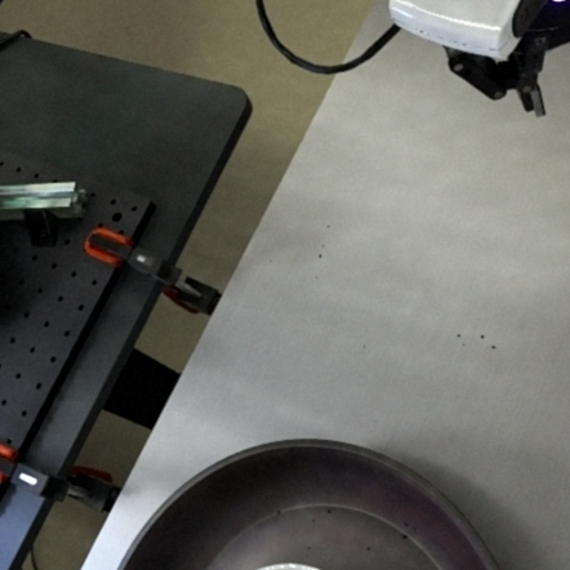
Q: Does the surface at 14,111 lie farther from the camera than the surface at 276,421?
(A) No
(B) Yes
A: (B) Yes
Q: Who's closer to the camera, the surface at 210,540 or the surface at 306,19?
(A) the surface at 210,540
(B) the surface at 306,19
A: (A) the surface at 210,540
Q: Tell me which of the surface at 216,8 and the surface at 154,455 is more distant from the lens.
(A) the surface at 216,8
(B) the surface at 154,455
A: (A) the surface at 216,8
